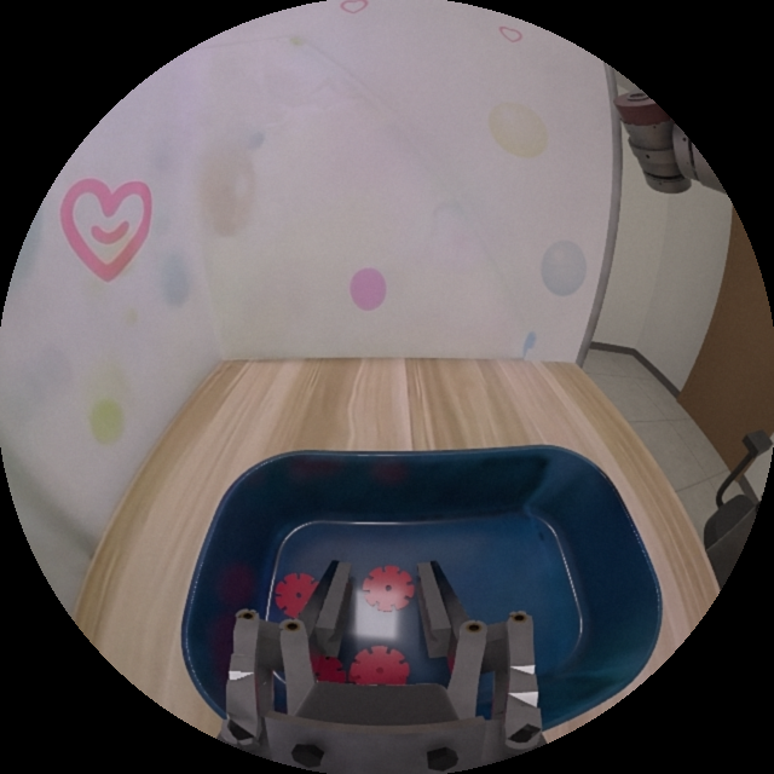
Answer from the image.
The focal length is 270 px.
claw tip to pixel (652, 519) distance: 25.9cm
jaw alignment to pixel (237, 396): left by 19.1cm / up by 12.6cm
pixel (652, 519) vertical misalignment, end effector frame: down by 1.4cm
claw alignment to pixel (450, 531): right by 4.7cm / up by 1.4cm
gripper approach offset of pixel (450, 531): 3.7cm
